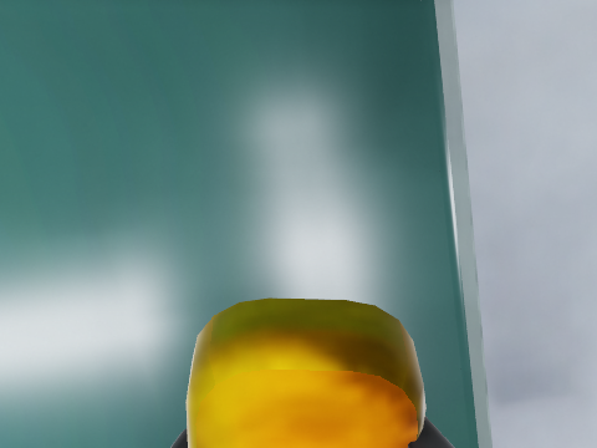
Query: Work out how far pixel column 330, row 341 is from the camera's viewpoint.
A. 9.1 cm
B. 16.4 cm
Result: A
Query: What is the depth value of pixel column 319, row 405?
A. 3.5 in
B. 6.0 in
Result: A
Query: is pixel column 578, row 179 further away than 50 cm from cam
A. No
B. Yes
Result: B
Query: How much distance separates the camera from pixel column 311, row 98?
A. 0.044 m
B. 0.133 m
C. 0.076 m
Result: B
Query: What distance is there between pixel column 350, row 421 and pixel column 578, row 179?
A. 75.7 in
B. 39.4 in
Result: B
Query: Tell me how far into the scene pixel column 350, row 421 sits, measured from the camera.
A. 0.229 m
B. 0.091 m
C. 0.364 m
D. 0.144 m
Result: B
